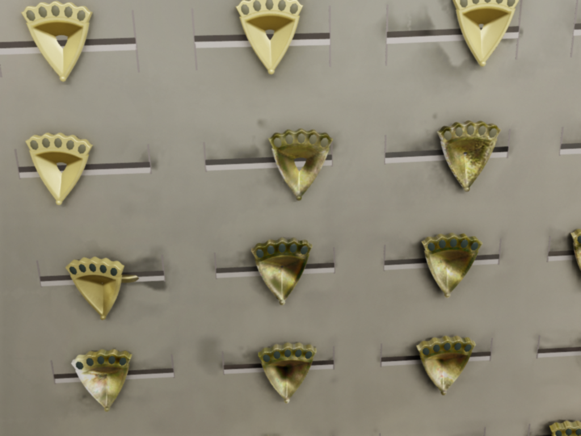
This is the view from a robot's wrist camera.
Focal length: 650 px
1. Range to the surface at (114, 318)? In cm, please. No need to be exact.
11 cm.
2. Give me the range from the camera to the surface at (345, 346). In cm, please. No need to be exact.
11 cm.
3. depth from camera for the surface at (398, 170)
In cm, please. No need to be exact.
10 cm.
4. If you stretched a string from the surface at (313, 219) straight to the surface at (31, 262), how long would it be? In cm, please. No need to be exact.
5 cm.
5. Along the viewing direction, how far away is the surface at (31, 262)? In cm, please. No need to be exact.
10 cm.
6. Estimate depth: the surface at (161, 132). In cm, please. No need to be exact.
10 cm.
